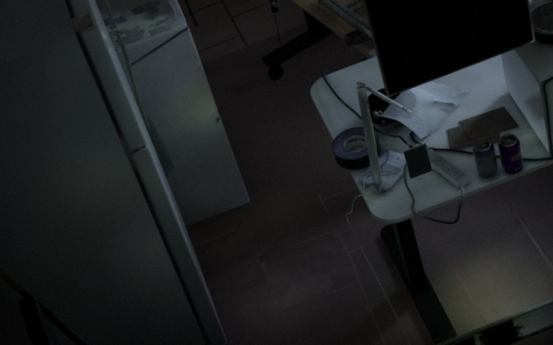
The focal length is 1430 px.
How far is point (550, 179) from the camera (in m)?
5.425
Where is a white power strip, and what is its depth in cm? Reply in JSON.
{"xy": [453, 172], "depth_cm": 443.4}
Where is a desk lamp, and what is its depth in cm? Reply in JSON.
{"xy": [390, 160], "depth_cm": 457.9}
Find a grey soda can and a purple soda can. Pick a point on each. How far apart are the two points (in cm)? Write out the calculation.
Grey soda can: at (486, 159), depth ≈ 436.6 cm
Purple soda can: at (510, 143), depth ≈ 434.8 cm
Difference in the image plane ≈ 8.7 cm
Depth difference = 436.6 - 434.8 = 1.8 cm
Distance = √(difference in the image plane² + depth difference²) = √(8.7² + 1.8²) = 8.9 cm
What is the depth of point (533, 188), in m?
5.410
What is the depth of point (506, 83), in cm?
465.5
